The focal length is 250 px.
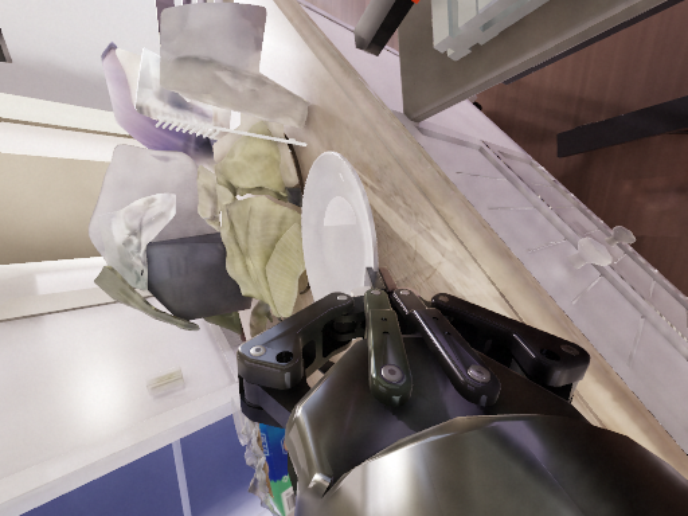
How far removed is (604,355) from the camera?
0.172 meters

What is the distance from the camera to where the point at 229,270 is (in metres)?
0.451

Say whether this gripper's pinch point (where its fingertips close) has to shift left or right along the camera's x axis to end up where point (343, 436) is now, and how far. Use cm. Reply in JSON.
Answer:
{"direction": "left", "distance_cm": 2.2}

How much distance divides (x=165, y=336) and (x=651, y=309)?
1920 millimetres

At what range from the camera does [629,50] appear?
68.1 cm

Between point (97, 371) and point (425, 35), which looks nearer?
point (425, 35)

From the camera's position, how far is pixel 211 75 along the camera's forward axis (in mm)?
271

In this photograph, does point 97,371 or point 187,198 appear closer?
point 187,198

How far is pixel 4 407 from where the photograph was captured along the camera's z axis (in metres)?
0.963

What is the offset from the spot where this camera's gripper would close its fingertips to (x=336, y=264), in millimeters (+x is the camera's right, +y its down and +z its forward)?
(-29, -9, 79)

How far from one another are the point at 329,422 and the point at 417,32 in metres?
0.371

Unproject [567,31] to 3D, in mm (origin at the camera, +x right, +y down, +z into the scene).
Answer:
(166, -168, 181)

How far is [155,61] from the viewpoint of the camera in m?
0.410

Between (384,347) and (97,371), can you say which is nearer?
(384,347)

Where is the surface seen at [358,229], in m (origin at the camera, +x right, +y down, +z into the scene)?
(0.012, -0.024, 0.200)

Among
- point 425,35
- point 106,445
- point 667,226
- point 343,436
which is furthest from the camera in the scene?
point 106,445

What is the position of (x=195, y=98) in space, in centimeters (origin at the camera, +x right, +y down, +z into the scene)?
(-16.3, -17.5, 26.9)

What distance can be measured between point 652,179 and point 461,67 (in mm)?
855

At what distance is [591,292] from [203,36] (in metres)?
0.474

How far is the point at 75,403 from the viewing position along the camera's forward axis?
98.7 centimetres

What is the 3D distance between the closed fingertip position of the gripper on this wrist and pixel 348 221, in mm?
66

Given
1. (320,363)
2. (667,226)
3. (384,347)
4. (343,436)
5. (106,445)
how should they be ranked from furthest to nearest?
1. (106,445)
2. (667,226)
3. (320,363)
4. (384,347)
5. (343,436)

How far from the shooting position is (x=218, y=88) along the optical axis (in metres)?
0.275

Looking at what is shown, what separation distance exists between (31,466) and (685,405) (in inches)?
57.04

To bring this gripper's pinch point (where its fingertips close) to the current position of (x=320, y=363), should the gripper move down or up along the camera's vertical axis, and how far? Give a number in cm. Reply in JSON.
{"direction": "down", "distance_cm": 3.2}

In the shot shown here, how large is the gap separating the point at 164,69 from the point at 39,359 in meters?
1.865

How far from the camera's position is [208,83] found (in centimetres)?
26.9
